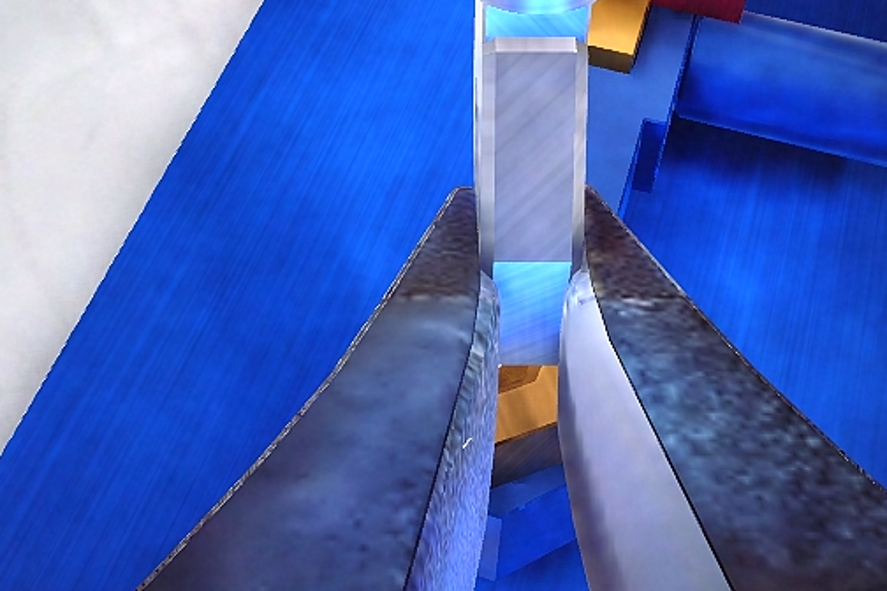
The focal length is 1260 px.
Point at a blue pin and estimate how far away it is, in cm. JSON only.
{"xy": [791, 90], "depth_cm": 17.5}
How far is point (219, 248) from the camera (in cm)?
18.7
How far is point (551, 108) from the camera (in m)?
0.094
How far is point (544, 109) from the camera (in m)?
0.094
